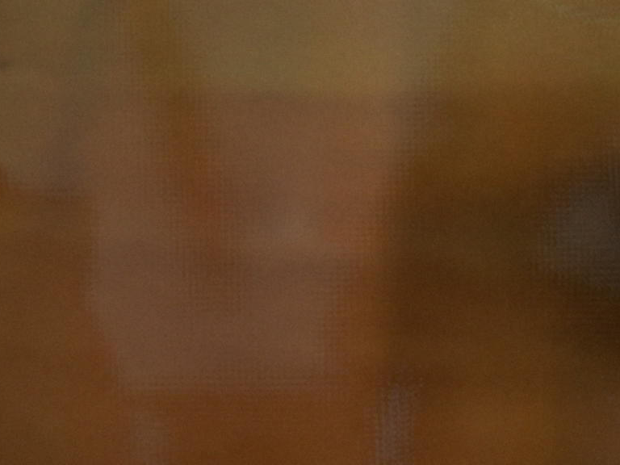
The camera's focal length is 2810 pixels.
How far away from the viewer does point (546, 85) sit, in cm?
~56.7 cm.
From where this photo was taken, how far away is point (242, 247), in cm?
~55.3 cm.
Estimate how far point (326, 186) lies from point (242, 247) in the physical scene. In cm, please.
~2.1 cm.
